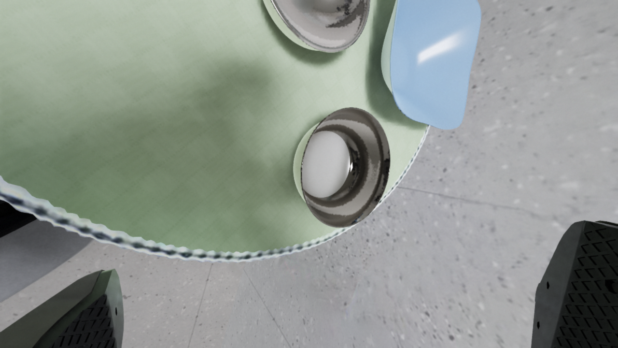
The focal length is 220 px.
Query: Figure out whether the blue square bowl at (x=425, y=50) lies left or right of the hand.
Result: right
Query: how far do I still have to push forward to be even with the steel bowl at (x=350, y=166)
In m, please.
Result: 0.218
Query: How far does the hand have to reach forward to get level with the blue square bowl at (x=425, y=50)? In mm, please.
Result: 298
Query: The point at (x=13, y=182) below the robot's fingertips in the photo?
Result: no
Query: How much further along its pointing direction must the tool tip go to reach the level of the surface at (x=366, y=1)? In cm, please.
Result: 18.1
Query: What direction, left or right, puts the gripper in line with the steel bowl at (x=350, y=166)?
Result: right
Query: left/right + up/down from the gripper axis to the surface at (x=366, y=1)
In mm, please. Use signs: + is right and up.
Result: 52, 175
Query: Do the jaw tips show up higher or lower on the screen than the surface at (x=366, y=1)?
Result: lower
